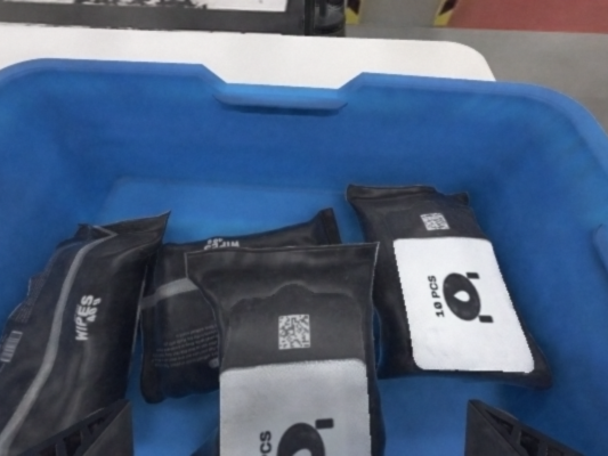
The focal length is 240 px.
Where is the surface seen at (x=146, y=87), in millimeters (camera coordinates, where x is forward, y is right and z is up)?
(136, -92, 82)

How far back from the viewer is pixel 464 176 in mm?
174

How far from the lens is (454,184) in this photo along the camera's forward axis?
18.2 centimetres

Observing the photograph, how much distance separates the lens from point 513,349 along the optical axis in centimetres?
11.5

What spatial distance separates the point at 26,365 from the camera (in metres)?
0.102

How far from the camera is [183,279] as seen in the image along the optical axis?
4.93 inches

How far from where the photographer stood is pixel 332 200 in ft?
0.619

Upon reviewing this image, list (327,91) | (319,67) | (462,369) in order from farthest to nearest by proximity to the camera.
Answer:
(319,67), (327,91), (462,369)

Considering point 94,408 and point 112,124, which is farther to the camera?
point 112,124

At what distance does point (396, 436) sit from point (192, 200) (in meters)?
0.194

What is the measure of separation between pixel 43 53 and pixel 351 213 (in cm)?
40.1

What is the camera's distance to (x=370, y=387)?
0.094 meters

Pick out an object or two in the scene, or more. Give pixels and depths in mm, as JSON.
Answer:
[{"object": "black package", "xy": [290, 387], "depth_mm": 89}]

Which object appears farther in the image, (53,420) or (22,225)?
(22,225)

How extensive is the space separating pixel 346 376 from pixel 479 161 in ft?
0.516

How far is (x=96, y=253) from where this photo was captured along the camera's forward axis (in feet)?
0.382

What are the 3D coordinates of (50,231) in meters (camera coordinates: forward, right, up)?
(0.142, -0.158, -0.003)

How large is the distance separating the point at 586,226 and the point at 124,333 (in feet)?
0.731
